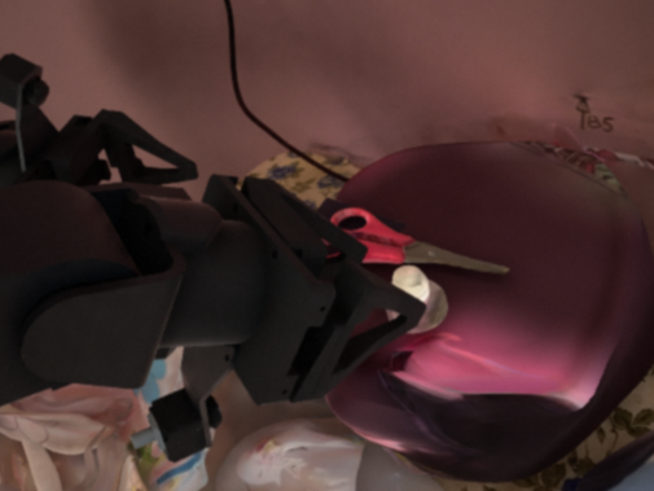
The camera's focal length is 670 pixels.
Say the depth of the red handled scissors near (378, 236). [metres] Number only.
0.430
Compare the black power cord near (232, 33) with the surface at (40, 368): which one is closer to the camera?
surface at (40, 368)
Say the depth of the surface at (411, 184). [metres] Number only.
0.490
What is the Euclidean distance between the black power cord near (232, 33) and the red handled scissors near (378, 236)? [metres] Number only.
0.283
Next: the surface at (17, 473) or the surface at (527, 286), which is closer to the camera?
surface at (527, 286)
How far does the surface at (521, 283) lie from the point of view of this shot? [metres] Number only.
0.399
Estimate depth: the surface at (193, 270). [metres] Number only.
0.266
